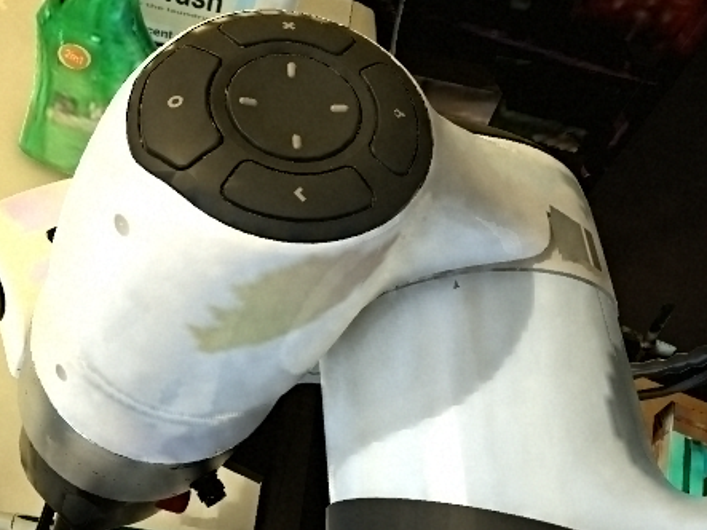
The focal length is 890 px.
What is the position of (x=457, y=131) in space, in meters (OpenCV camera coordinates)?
(0.028, -0.036, 0.244)

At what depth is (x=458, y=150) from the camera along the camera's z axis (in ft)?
0.766

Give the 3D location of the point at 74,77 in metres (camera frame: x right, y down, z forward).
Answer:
(-0.206, -0.138, 0.650)

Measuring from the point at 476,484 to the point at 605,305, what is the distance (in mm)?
75

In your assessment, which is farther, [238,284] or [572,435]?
[572,435]

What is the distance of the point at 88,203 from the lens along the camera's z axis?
213mm

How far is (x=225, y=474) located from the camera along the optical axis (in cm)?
61.9

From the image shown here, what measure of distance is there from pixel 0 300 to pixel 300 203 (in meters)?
0.169

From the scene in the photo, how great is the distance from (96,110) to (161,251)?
1.657 ft

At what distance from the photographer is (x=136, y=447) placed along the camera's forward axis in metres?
0.275

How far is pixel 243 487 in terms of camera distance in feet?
2.025

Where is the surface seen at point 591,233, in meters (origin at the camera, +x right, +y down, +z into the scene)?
(0.072, -0.010, 0.274)

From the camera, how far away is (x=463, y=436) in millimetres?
229

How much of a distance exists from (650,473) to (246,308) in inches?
4.53

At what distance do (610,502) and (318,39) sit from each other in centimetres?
13.4

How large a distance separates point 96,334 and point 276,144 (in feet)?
0.245

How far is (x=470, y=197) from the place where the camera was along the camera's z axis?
0.231 meters

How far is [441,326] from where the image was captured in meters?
0.245

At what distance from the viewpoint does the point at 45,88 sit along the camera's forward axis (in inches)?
26.27
